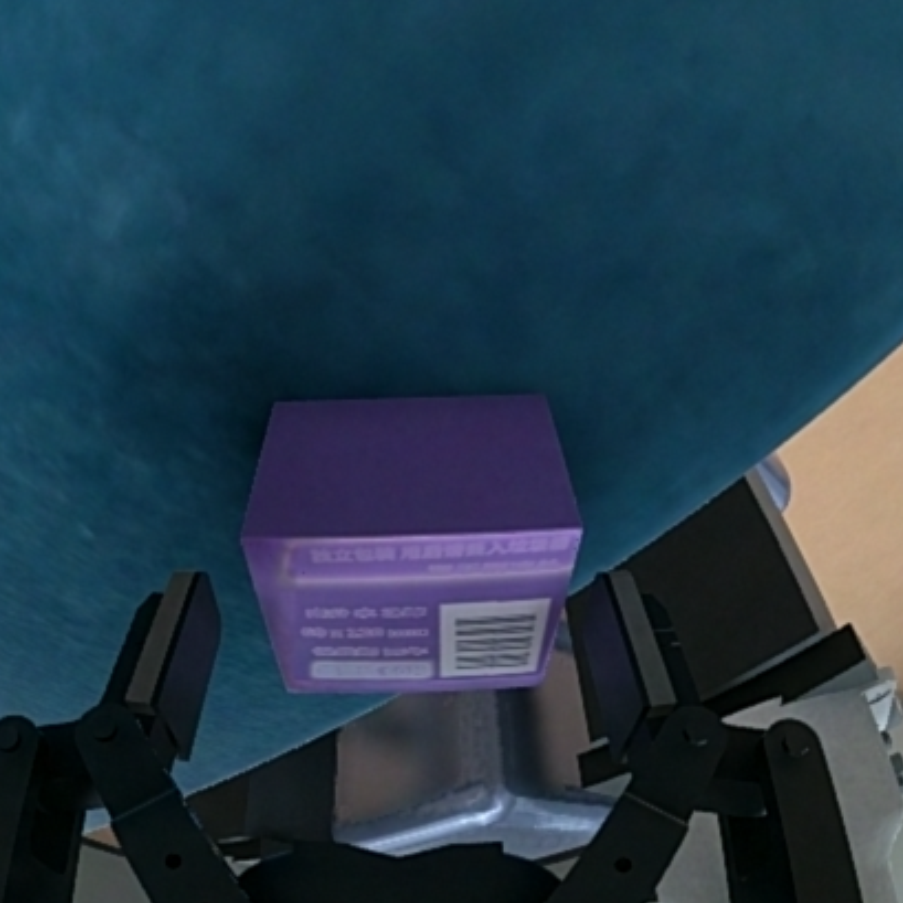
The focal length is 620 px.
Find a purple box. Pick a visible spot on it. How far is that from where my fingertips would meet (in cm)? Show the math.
Where the fingertips would meet: pixel (401, 585), depth ≈ 13.7 cm
Purple box: pixel (422, 539), depth ≈ 11.5 cm
Forward = object depth - fingertip depth = 11.5 - 13.7 = -2.2 cm
Right of the fingertips ≈ 0.4 cm
Down from the fingertips ≈ -1.6 cm
Straight-line distance = sqrt(forward^2 + right^2 + down^2) = sqrt((-2.2)^2 + 0.4^2 + (-1.6)^2) = 2.7 cm
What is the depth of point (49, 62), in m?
0.096
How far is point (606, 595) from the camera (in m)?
0.120
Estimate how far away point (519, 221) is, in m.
0.122
